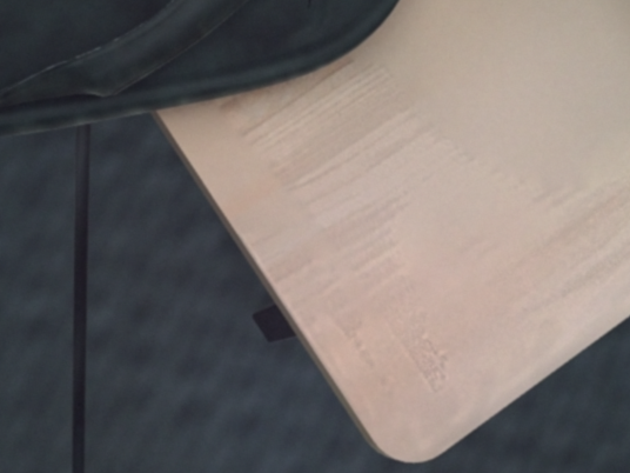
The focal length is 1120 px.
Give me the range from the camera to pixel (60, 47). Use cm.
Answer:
49.1 centimetres
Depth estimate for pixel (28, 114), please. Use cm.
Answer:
48.2 centimetres
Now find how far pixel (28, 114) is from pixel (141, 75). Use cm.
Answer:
5.2 centimetres
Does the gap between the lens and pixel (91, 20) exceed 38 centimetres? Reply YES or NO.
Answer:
YES
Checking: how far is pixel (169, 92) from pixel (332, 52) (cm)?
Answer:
7.8 centimetres
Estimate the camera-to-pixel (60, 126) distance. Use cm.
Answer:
49.8 centimetres
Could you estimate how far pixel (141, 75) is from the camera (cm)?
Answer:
48.1 centimetres
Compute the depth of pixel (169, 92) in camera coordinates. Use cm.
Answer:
49.6 centimetres
